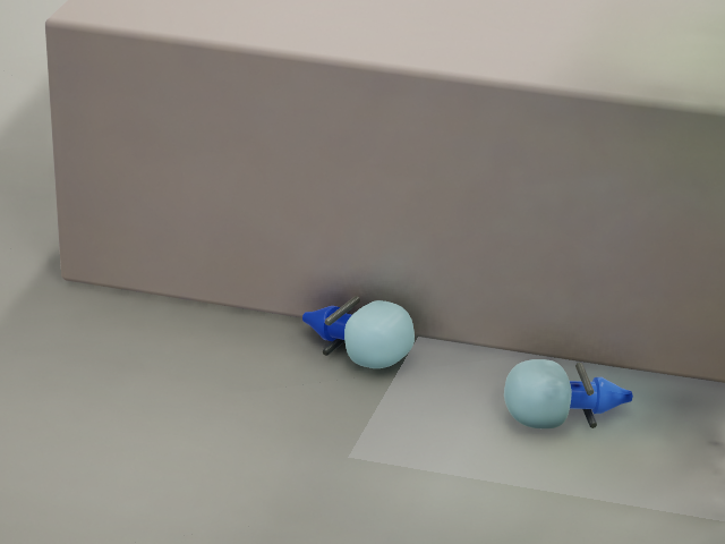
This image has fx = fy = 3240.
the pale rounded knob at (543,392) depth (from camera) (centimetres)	58.8
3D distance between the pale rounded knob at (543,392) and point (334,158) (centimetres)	6.1
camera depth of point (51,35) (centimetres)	61.3
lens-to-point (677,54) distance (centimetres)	59.7
